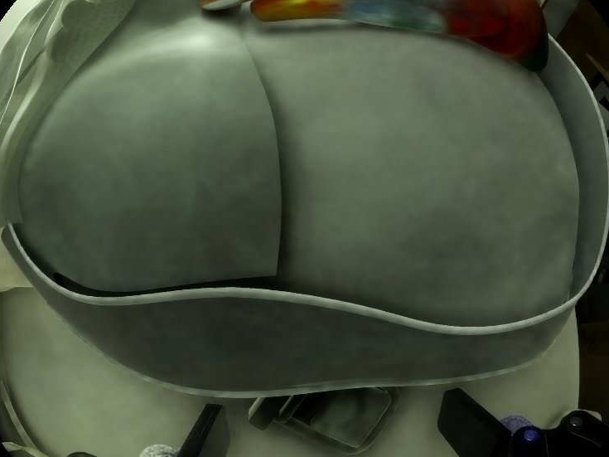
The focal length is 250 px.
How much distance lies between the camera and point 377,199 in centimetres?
6.8

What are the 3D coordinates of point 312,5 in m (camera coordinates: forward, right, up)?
(0.072, 0.003, 0.087)

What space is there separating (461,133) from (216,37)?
0.095 m

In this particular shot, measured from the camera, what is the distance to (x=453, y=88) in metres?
0.068

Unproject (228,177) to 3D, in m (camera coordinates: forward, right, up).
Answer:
(0.054, -0.017, 0.011)

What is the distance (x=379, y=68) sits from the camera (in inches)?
2.71

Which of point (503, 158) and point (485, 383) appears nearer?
point (503, 158)

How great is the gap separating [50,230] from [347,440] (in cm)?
13.4

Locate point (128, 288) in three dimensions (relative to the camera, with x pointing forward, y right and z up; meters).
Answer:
(0.052, -0.044, -0.015)

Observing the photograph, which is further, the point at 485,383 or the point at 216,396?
the point at 485,383

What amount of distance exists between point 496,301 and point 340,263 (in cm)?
6.7

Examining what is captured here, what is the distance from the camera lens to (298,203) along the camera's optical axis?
0.224 feet

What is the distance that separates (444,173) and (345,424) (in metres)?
0.099

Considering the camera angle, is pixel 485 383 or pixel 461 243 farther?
pixel 485 383

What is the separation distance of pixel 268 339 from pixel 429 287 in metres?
0.052

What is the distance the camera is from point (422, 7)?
66 millimetres

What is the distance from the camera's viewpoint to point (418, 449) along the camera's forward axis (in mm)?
85

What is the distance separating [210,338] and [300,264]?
0.033 m

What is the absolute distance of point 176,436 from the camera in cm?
8.5

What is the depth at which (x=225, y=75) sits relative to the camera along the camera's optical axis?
0.199 ft

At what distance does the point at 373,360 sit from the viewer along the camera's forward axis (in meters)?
0.068
